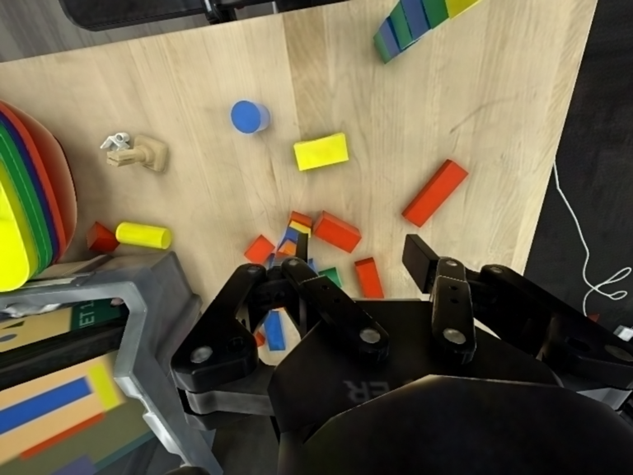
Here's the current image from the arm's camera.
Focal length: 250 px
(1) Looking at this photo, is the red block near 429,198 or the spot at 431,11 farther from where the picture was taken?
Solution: the red block near 429,198
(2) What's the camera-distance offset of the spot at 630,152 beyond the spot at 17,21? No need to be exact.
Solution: about 21 centimetres
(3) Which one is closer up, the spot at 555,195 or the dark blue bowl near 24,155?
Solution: the dark blue bowl near 24,155
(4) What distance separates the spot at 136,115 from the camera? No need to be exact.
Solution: about 30 centimetres
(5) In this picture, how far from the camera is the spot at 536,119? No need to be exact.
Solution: about 30 centimetres
